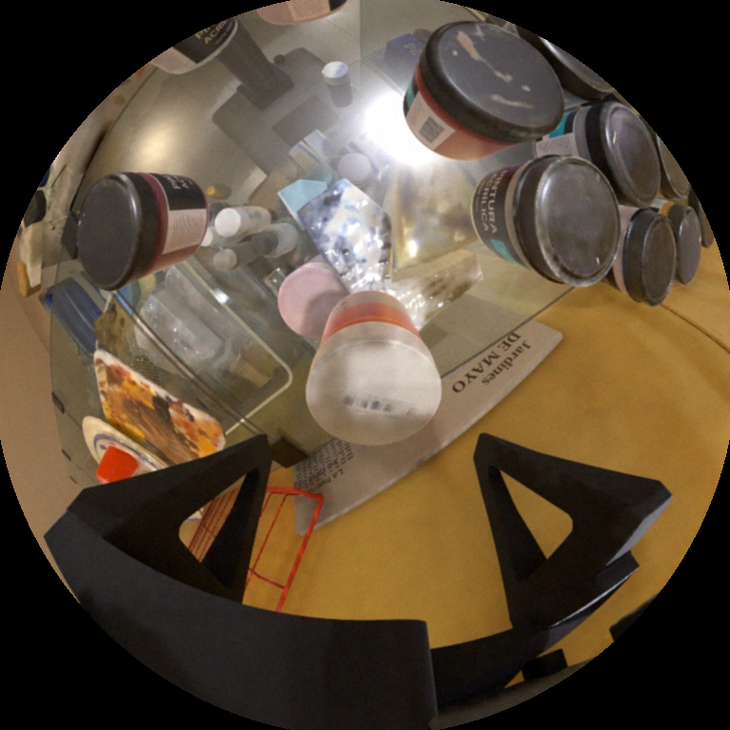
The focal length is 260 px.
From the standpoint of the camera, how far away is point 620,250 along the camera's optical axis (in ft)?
0.310

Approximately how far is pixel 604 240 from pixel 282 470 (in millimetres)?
391

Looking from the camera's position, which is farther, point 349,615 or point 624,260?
point 349,615

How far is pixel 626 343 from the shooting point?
12.0 cm

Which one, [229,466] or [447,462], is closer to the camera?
[229,466]

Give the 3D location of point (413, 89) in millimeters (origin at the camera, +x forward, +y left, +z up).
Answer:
(71, -24, 133)

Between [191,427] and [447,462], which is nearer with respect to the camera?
[447,462]

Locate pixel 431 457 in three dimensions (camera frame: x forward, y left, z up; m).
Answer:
(0.189, -0.052, -0.073)

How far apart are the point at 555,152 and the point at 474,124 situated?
8.5 centimetres

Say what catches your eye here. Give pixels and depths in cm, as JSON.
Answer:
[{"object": "paint palette tray", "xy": [177, 419], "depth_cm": 22.6}]

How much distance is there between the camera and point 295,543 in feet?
0.668

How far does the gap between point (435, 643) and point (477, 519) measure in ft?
0.276

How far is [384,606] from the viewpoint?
11.4 centimetres

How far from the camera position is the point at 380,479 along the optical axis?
0.197 metres

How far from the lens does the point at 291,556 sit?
0.630 ft

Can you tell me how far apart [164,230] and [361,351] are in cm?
12.7

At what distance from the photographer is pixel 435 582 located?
11.1 centimetres

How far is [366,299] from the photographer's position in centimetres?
14.6
